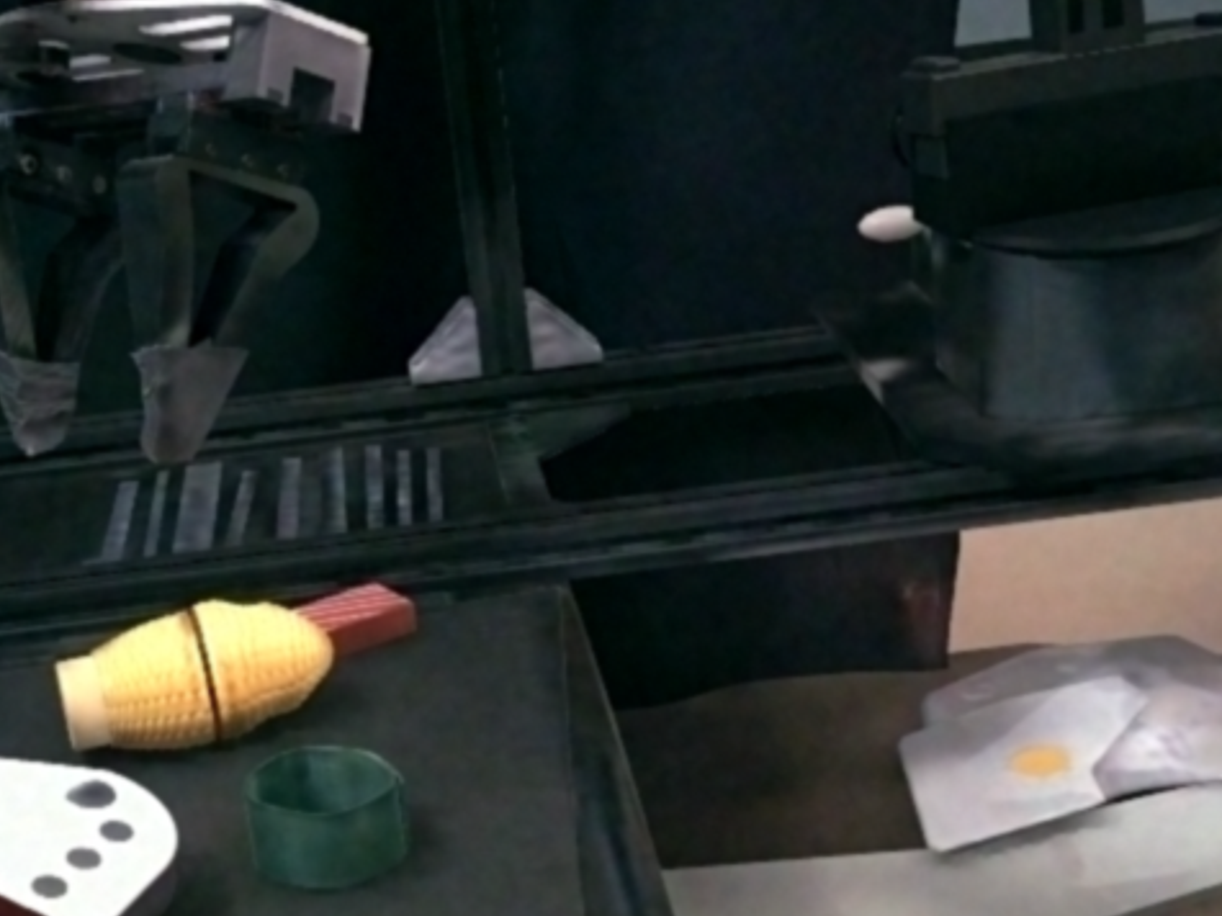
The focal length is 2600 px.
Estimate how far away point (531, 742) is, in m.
0.739
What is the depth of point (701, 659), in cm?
111.8
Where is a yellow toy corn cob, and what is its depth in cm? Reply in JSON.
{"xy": [163, 680], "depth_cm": 73.9}
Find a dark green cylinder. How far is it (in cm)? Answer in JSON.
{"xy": [320, 829], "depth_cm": 66.1}
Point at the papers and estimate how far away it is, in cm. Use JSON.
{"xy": [1050, 755], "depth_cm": 99.8}
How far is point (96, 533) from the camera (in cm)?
94.5
